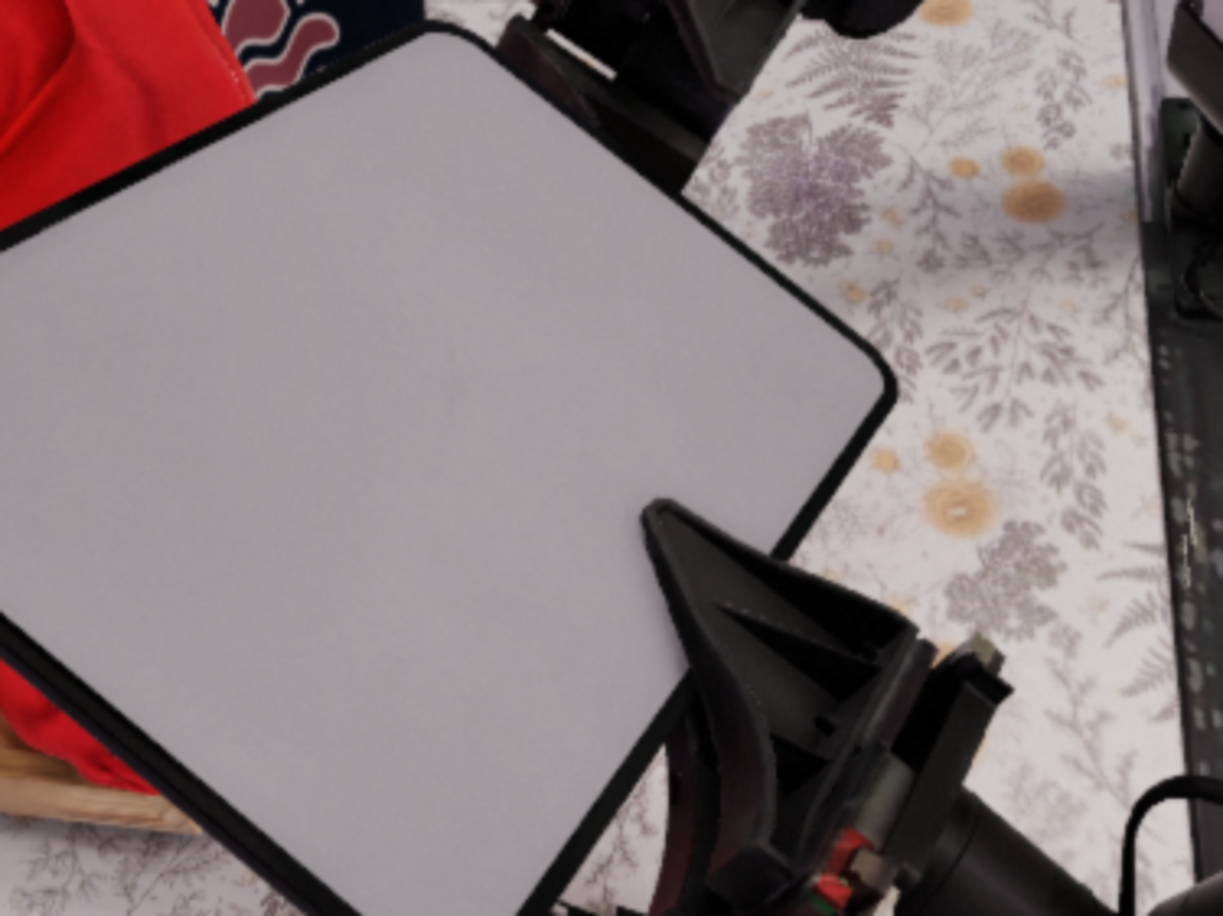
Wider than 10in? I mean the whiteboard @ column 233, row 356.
No.
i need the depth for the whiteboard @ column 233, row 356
14.1in.
